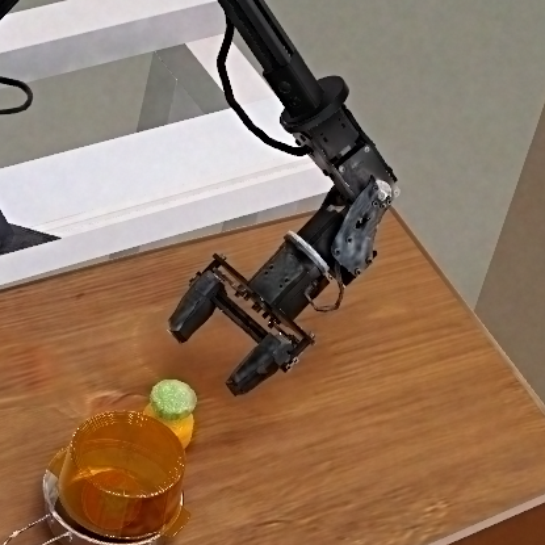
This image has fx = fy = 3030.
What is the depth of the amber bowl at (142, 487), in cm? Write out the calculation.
Actual size ~ 8.8 cm
Opposite edges: (112, 411), (123, 539)
Size in the image = sqrt((123 - 112)**2 + (539 - 411)**2) = 128 px
Depth = focal length * actual size / size in the image = 3030 * 8.8 / 128 = 208.3 cm
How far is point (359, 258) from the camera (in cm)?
211.9
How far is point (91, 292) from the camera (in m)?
2.219
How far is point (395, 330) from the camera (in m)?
2.260
